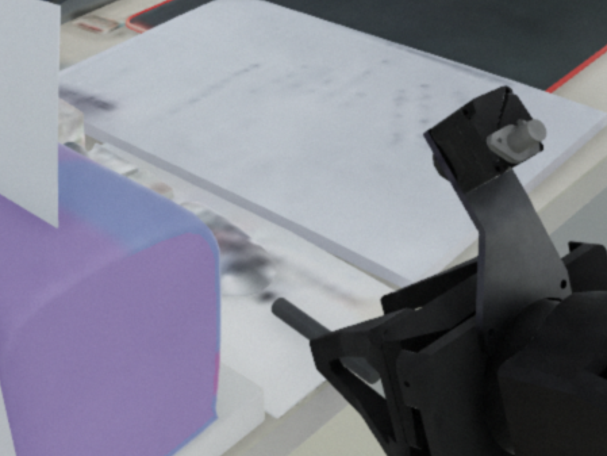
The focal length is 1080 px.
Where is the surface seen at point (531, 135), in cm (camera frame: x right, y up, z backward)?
(7.1, 2.9, -33.5)

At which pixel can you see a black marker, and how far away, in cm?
(296, 320), 49.0 cm

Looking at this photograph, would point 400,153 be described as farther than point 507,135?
Yes

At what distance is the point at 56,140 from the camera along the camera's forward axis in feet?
1.116

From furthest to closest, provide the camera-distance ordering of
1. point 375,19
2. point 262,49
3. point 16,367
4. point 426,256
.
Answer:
point 375,19 → point 262,49 → point 426,256 → point 16,367

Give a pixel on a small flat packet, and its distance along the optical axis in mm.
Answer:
[93,26], 769 mm

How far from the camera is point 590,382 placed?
319 mm

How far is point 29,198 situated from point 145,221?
0.128ft

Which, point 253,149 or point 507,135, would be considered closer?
point 507,135

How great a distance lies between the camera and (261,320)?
50.4 centimetres

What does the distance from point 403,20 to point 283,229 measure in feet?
0.888

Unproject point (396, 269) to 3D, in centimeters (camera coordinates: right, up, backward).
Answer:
(4.5, -2.0, -52.5)

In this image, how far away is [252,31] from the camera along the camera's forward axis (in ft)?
2.446

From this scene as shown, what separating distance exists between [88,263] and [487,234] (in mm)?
130

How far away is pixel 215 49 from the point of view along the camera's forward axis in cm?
72.3

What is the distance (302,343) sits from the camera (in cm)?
49.0

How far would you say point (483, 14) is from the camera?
0.784m

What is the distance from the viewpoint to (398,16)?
781mm

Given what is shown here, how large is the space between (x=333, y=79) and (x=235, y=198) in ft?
0.472
